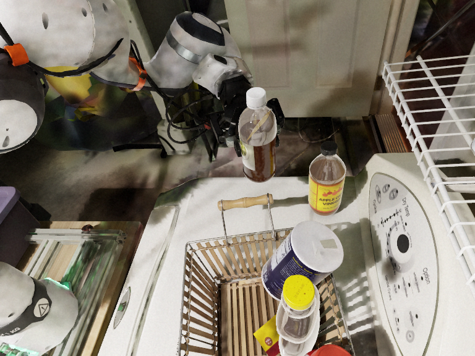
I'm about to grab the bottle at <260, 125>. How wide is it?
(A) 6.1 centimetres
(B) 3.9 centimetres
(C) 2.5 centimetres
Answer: A
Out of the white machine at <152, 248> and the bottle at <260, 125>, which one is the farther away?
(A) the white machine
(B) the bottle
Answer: A
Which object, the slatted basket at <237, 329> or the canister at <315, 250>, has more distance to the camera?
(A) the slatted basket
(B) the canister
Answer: A
